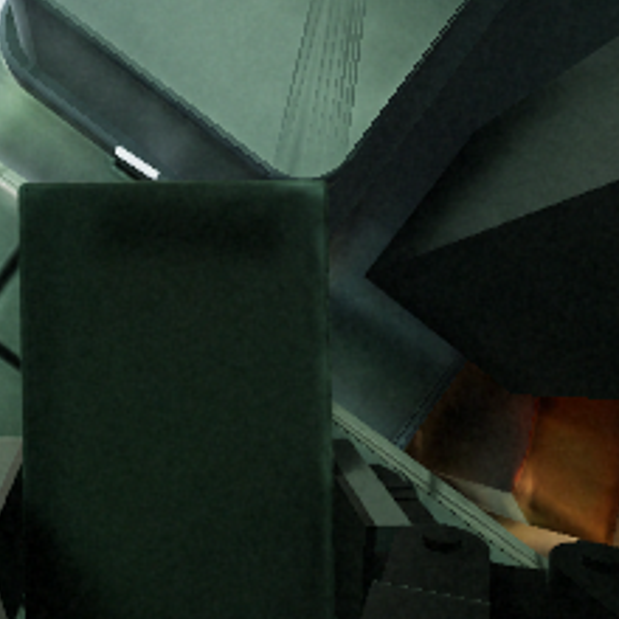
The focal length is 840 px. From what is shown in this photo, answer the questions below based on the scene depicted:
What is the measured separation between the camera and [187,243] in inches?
5.23

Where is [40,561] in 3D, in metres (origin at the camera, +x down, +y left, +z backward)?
(0.039, 0.042, -0.124)

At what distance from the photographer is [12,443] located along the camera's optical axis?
0.461 feet

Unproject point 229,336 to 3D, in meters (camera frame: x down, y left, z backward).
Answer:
(0.004, 0.013, -0.133)

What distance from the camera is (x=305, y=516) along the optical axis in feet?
0.439

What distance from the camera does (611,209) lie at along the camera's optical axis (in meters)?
0.356

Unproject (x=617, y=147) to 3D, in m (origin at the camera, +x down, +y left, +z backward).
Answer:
(-0.064, -0.119, -0.362)

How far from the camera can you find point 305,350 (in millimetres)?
136

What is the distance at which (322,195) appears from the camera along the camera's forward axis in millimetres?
139

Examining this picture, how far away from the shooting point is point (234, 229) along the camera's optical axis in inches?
5.31

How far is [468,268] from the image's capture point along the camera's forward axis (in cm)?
49.7

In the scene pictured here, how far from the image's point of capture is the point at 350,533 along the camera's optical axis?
0.127 meters
